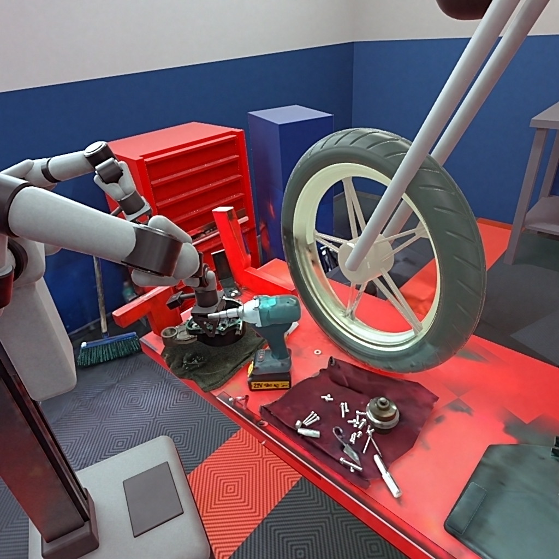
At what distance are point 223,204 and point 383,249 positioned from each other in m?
1.393

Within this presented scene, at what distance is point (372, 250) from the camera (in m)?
0.944

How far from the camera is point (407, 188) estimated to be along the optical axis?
0.780 metres

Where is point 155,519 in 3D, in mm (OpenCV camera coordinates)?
(-370, 714, 1240)

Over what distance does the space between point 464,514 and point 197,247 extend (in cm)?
177.2

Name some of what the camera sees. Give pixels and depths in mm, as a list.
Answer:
- blue broom (101, 309): 2042 mm
- motorcycle wheel (462, 275): 758 mm
- maroon shop rag (337, 382): 1039 mm
- round engine component (375, 412): 877 mm

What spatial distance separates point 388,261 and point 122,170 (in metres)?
0.679

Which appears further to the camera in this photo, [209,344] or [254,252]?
[254,252]

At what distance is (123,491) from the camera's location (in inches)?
52.36

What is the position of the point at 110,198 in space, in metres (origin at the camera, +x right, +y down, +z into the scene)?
(-0.870, -0.418, 2.145)

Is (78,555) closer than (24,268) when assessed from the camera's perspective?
No

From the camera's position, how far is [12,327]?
79.1 cm

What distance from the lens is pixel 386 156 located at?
801 millimetres

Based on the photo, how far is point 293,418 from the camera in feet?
3.130

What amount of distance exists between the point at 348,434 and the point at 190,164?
5.015ft

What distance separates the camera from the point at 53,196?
2.018ft

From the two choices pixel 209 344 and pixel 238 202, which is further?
pixel 238 202

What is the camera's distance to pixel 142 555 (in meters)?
1.163
